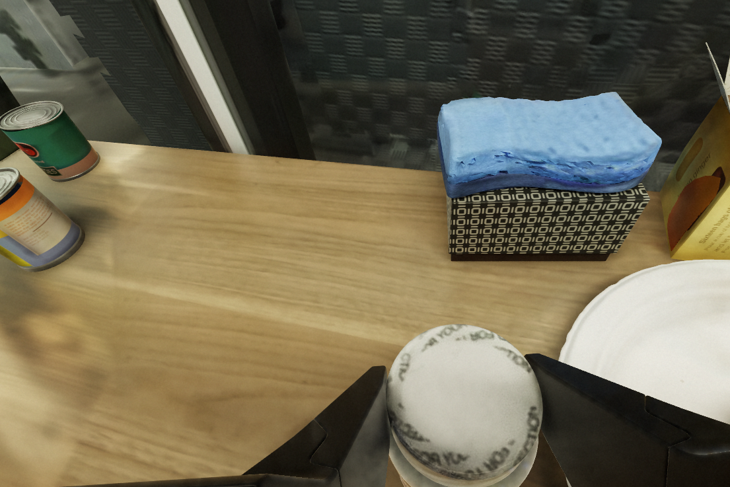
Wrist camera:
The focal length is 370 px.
How far across, left or right, is the green can @ x=64, y=151 from the jaws? Give it in millimeters. Tell me briefly. Answer: That's 338 mm left.
Please report the left/right offset of the patterned box @ x=608, y=219 from the gripper. Give it in millimeters. Tell me briefly. Answer: Looks like 111 mm right.
Robot, how far forward along the gripper's axis is the green can @ x=64, y=151 from your fingertips? Give it in millimeters. Tell me briefly. Answer: The green can @ x=64, y=151 is 266 mm ahead.
How far is the fingertip position from the blue sponge @ x=574, y=147? Give it in millimeters. Tell me briefly. Answer: It's 158 mm.
if the hand moves 50 mm straight ahead, does it still fall short of the patterned box @ x=608, y=219
Yes or no? Answer: Yes
